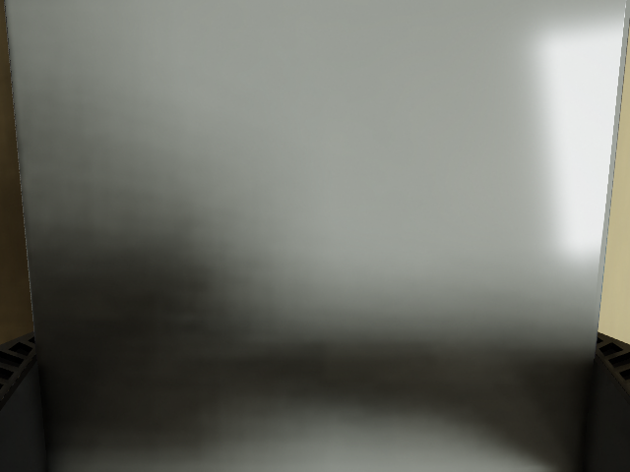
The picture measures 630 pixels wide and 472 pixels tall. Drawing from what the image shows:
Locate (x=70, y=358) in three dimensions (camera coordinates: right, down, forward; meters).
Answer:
(-0.045, 0.023, 0.157)

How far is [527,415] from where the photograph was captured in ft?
0.531

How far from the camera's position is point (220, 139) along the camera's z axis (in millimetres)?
147

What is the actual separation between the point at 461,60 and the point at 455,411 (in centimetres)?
6.5

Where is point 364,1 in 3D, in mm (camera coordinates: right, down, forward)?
(8, -39, 141)

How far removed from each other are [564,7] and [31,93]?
0.090 m

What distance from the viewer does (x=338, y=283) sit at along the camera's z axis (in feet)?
0.506

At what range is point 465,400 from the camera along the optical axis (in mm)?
161

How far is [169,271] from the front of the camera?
153 mm

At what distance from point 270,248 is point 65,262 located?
3.7 centimetres

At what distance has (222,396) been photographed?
0.160 metres

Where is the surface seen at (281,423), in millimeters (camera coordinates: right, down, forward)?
(-6, 36, 162)

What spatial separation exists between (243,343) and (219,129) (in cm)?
4.0

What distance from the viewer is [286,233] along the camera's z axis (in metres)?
0.151

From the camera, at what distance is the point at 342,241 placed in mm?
152

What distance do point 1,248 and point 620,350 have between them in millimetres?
152

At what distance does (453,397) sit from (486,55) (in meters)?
0.063

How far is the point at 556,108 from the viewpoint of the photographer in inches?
5.75
